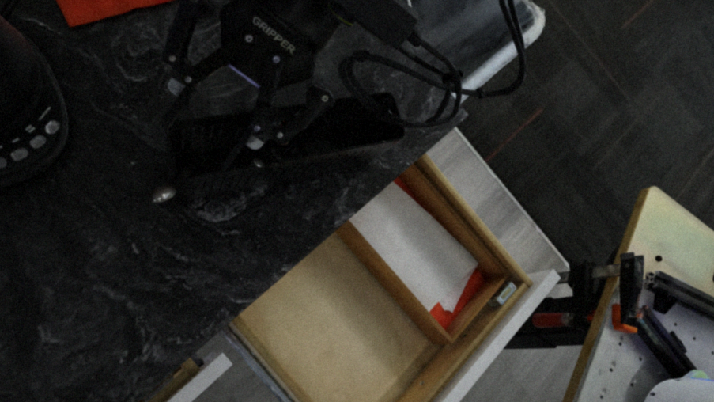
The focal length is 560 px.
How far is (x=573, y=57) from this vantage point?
2105 mm

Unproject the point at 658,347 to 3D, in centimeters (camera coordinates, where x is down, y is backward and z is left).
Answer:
(20.4, -76.2, -41.8)

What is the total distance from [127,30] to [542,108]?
162.5cm

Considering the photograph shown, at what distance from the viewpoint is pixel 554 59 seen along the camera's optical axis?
2069 millimetres

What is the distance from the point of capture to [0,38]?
0.508 m

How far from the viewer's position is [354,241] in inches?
32.59

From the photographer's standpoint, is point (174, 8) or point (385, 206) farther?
point (385, 206)

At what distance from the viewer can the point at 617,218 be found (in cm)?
198.0

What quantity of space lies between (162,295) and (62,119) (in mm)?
215

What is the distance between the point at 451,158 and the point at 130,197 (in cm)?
131.2

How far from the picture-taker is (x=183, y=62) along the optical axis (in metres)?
0.437

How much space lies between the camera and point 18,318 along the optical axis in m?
0.570

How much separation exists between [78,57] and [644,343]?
0.827 m

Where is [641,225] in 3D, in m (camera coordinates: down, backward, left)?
(0.038, -0.844, -0.439)

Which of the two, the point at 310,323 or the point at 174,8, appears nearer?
the point at 174,8

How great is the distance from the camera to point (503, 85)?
1957 mm

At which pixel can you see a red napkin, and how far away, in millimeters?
(443, 314), 876 millimeters

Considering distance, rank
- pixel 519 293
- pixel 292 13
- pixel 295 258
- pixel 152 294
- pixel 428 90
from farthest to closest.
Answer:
pixel 519 293, pixel 428 90, pixel 295 258, pixel 152 294, pixel 292 13
